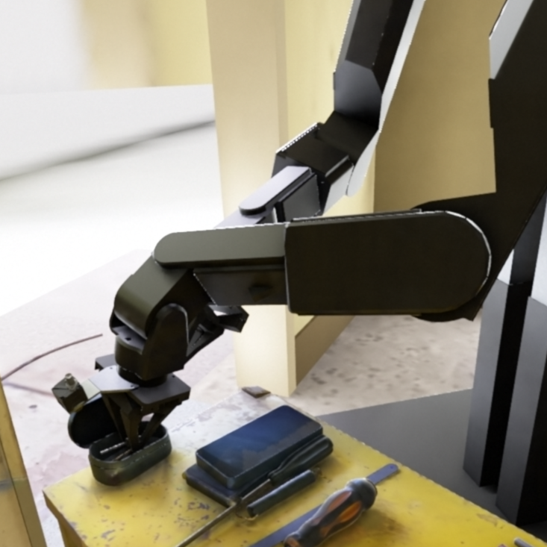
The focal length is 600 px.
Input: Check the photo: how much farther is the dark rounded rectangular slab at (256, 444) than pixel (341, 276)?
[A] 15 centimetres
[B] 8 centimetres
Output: [A]
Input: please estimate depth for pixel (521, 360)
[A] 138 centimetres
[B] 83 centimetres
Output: [B]
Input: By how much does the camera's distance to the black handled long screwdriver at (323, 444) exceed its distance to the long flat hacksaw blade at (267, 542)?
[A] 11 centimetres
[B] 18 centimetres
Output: [A]
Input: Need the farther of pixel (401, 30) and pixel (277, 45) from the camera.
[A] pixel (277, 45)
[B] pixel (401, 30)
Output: [A]
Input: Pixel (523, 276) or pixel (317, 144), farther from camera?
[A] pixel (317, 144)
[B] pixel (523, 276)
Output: [A]
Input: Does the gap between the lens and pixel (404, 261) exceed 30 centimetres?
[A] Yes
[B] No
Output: [A]
